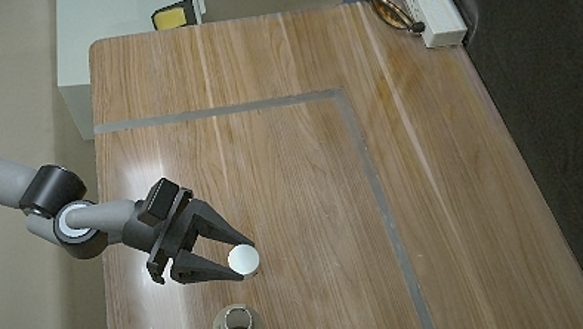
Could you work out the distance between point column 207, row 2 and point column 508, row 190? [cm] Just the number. 167.7
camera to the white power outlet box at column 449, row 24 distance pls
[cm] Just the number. 109.9
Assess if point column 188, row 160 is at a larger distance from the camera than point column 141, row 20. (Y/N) N
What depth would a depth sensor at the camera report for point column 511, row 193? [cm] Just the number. 98.6
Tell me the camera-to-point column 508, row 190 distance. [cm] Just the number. 98.8
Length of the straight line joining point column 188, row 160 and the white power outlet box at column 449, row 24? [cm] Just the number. 56.7
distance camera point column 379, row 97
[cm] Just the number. 106.4
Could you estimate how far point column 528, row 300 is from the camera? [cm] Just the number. 90.1
